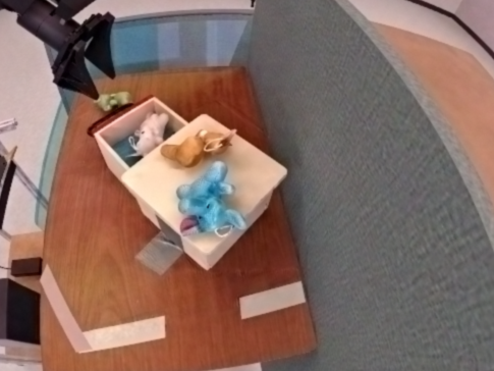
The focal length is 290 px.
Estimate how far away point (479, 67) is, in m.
0.90
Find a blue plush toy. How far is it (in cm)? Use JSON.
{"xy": [207, 210], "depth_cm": 29.1}
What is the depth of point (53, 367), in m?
0.31
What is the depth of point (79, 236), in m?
0.39
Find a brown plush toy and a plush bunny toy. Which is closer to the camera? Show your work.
Brown plush toy: pixel (218, 145), depth ≈ 33.8 cm
Plush bunny toy: pixel (153, 138), depth ≈ 38.7 cm
Compare the depths: 33.8 < 38.7
Closer to the camera: brown plush toy
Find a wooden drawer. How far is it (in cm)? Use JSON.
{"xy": [126, 123], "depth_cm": 40.4}
